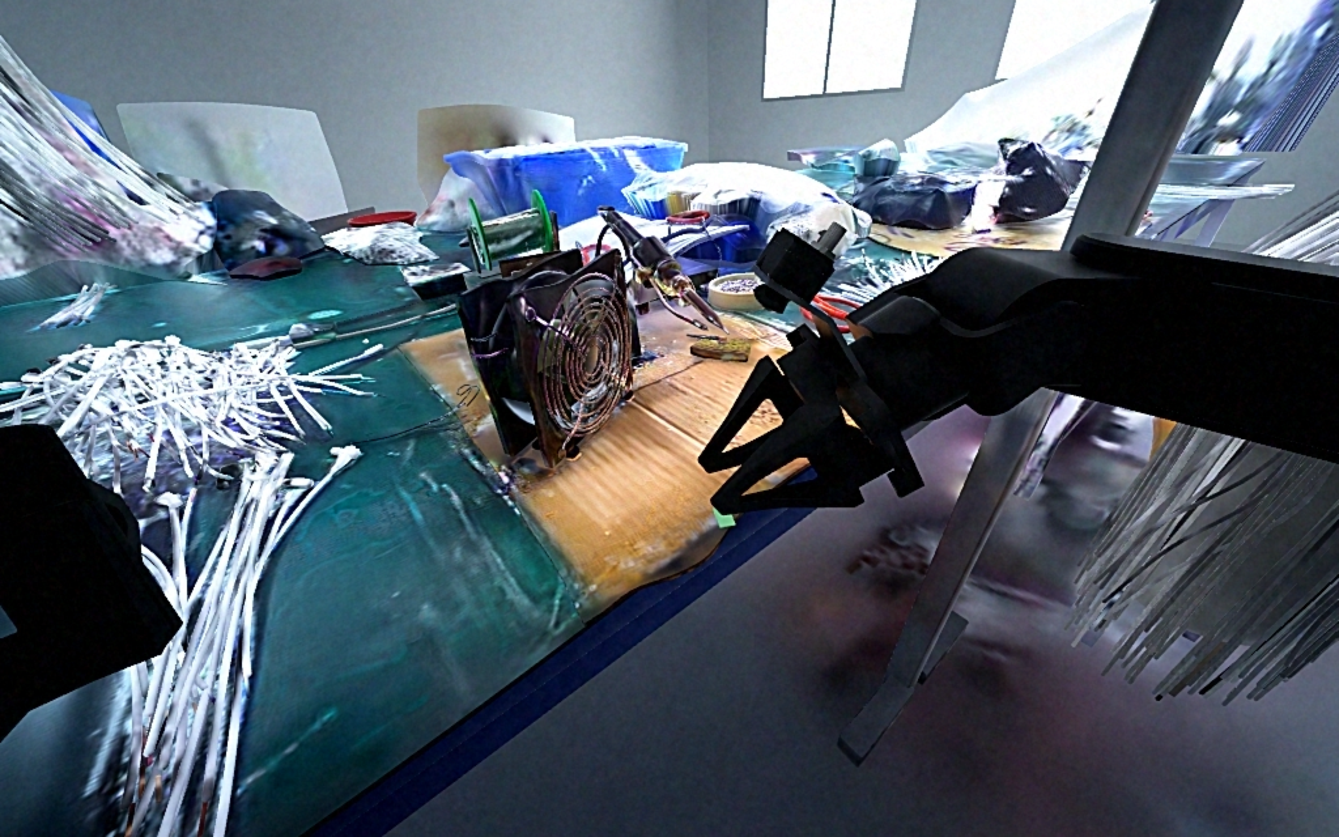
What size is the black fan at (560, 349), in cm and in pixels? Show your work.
Real size ≈ 13.2 cm
Edges: (531, 264), (590, 433)
Size in the image = √((590 − 531)² + (433 − 264)²) = 179 px
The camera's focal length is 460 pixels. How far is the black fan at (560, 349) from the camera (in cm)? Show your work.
Distance from the camera = focal length × real size / size in the image = 460 × 13.2 / 179 = 33.9 cm
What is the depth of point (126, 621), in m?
0.119
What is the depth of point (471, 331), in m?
0.293
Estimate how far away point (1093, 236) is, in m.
0.240
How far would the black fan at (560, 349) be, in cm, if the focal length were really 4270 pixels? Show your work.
Distance from the camera = focal length × real size / size in the image = 4270 × 13.2 / 179 = 314.9 cm
